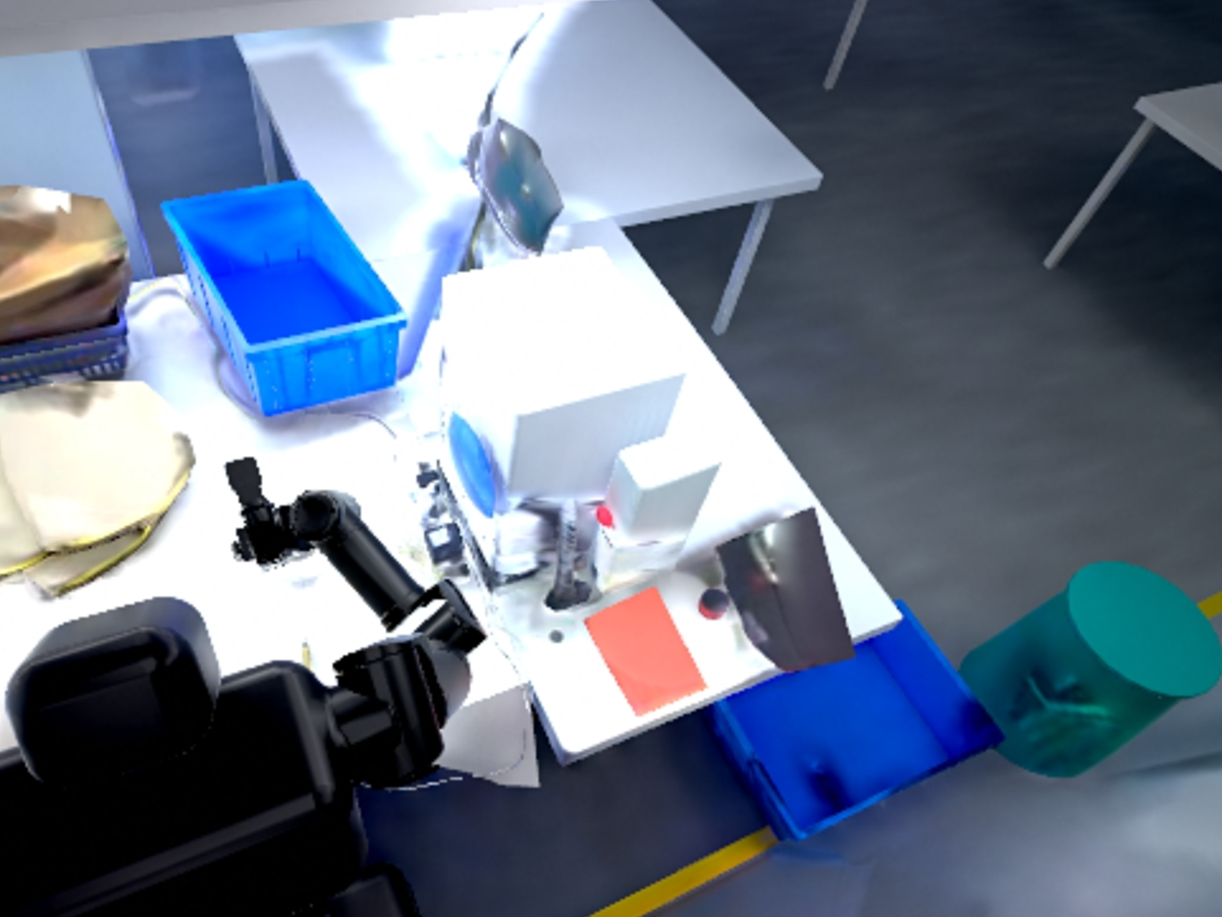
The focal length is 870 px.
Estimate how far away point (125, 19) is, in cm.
102.5
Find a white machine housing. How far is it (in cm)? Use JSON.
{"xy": [514, 394], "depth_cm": 117.7}
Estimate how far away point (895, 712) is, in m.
2.22
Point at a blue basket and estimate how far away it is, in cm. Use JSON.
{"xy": [105, 354], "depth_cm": 169.1}
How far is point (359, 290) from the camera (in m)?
1.78
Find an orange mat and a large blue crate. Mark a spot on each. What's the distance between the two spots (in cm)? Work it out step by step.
Orange mat: pixel (644, 669), depth ≈ 147.0 cm
Large blue crate: pixel (293, 344), depth ≈ 155.8 cm
Offset in the image plane ≈ 84.0 cm
Depth offset = 155.8 − 147.0 = 8.8 cm
Total distance = √(offset in the image plane² + depth offset²) = √(84.0² + 8.8²) = 84.5 cm
